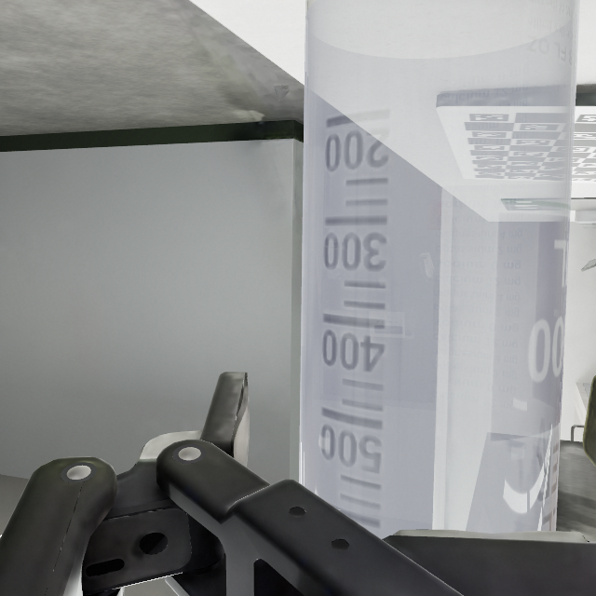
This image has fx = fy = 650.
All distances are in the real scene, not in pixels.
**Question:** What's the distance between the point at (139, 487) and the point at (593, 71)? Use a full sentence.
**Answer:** The actual distance between the point at (139, 487) and the point at (593, 71) is close to 0.303 meters.

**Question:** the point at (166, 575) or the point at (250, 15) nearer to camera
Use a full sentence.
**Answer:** In this photo, of the point at (166, 575) and the point at (250, 15), the one closer to the camera is the point at (166, 575).

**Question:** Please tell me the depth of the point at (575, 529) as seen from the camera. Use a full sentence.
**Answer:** The range from the camera to the point at (575, 529) is 1.105 meters.

